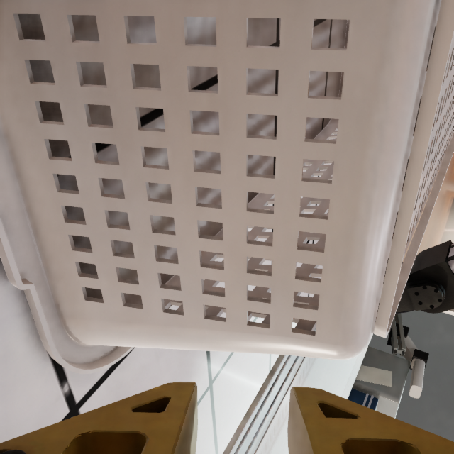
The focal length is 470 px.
The white plastic basket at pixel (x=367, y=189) is located 58 millimetres from the end effector's fingertips.
Relative to my fingers, point (x=289, y=332) is on my right.
Counting only the direction the gripper points, point (x=289, y=332) is ahead of the jaw tips by 48 millimetres.
Along the gripper's own axes, point (x=273, y=57) is offset from the fingertips by 6 millimetres to the right, 62 millimetres up and 38 millimetres forward.
